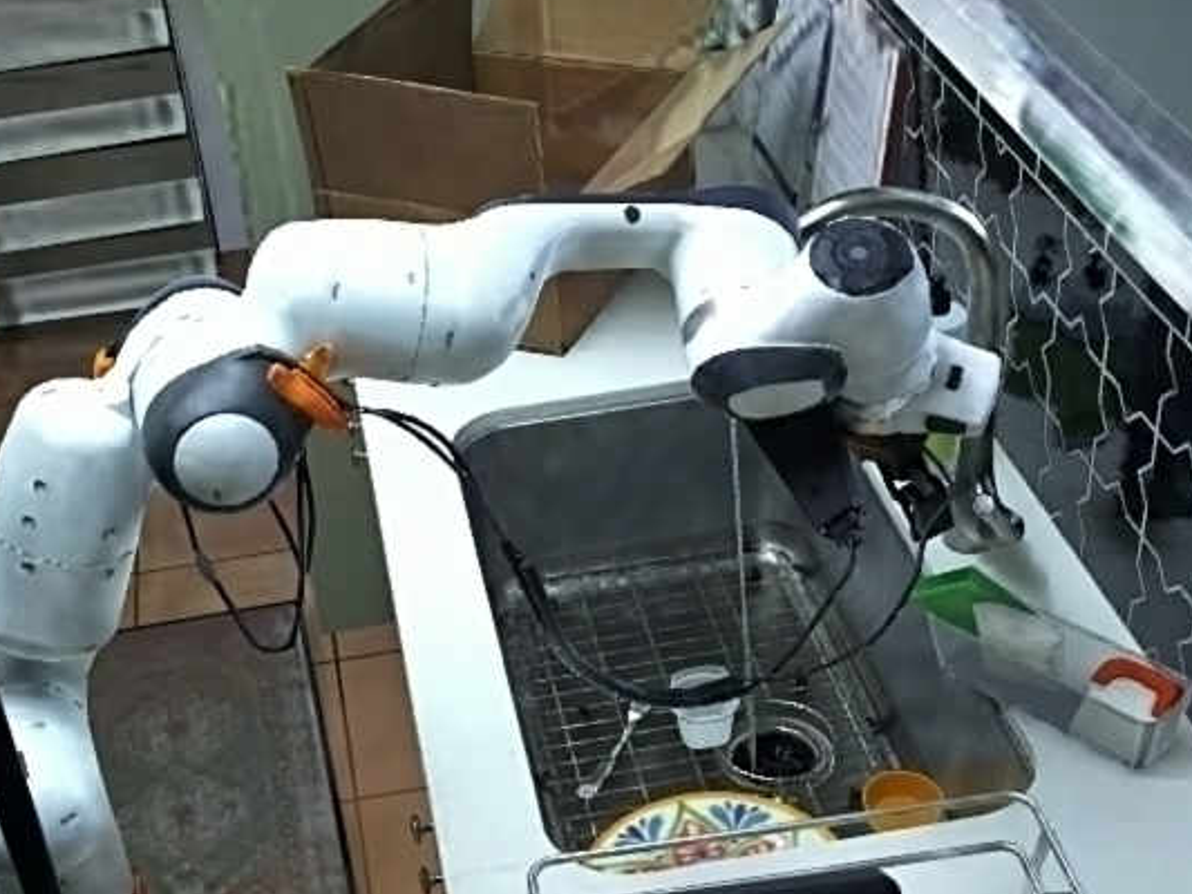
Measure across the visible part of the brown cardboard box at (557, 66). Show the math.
Real size ≈ 59.2 cm
Endpoints: (293, 104), (777, 35)
Size in the image = √((777 - 293)² + (104 - 35)²) = 489 px
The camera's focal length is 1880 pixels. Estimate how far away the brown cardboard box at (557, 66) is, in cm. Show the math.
Depth = focal length × real size / size in the image = 1880 × 59.2 / 489 = 227.6 cm
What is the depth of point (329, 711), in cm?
309.0
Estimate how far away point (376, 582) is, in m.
3.207
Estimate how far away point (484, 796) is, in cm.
159.0
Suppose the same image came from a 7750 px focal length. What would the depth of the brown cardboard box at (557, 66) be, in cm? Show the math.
Depth = focal length × real size / size in the image = 7750 × 59.2 / 489 = 938.2 cm
